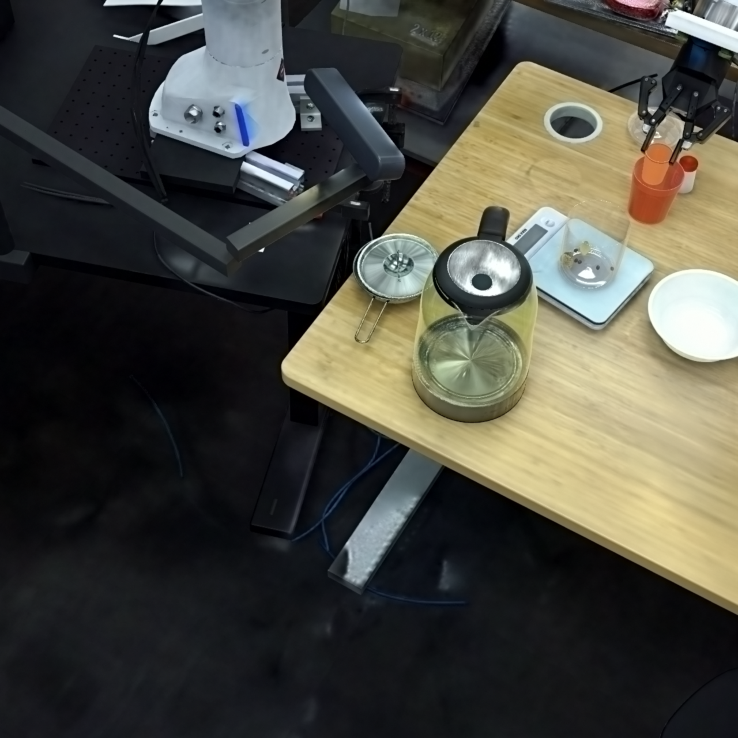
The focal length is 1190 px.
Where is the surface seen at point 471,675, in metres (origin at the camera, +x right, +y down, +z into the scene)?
(0.186, 0.556, 2.169)

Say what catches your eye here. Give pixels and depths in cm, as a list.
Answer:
- round silver utensil [400,301]: 169.7 cm
- glass kettle [459,347]: 147.6 cm
- metal pot lid [411,259]: 171.9 cm
- clear cup [605,259]: 163.5 cm
- white bowl [698,326]: 169.2 cm

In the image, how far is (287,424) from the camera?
2438mm

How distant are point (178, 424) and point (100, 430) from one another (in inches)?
6.27

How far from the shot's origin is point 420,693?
7.048ft

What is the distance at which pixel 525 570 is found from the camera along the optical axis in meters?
2.291

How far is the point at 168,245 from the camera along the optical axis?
69.39 inches

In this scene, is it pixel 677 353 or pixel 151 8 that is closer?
pixel 677 353

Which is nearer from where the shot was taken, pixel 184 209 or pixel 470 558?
pixel 184 209

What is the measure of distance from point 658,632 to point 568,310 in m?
0.823

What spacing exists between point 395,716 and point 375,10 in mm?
1722

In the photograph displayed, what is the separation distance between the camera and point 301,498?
7.679ft

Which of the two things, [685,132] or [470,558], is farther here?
[470,558]

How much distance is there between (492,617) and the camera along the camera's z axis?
2.235m

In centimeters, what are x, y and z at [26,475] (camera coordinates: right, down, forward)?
(-68.8, 21.3, 239.7)

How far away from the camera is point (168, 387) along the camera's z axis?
2525 mm

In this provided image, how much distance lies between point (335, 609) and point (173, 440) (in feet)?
1.625

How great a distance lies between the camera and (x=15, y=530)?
232.6 cm
